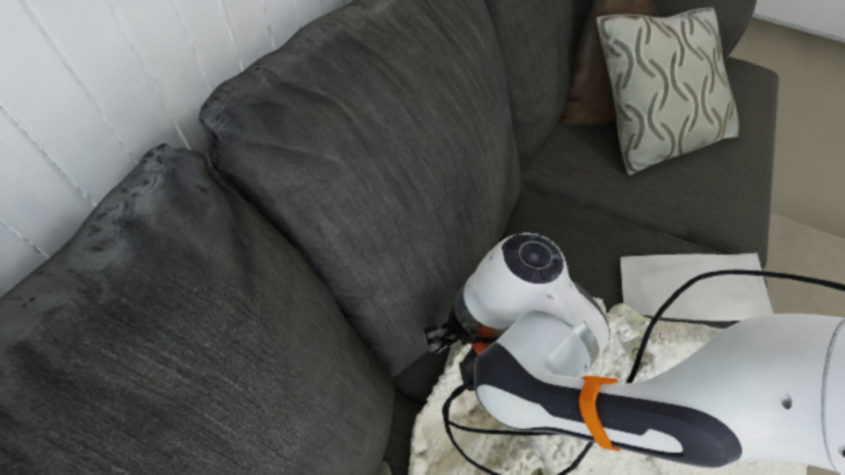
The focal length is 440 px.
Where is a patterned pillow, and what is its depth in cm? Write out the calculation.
Pixel: (644, 74)
Edges: (657, 17), (683, 154)
Span in the image = √((683 − 657)² + (154 − 17)²) = 139 px
True span ≈ 33.7 cm
Distance = focal length × true span ÷ span in the image = 440 × 33.7 ÷ 139 = 106.7 cm
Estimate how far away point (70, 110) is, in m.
0.51
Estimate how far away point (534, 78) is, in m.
1.00
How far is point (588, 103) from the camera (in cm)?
118.5
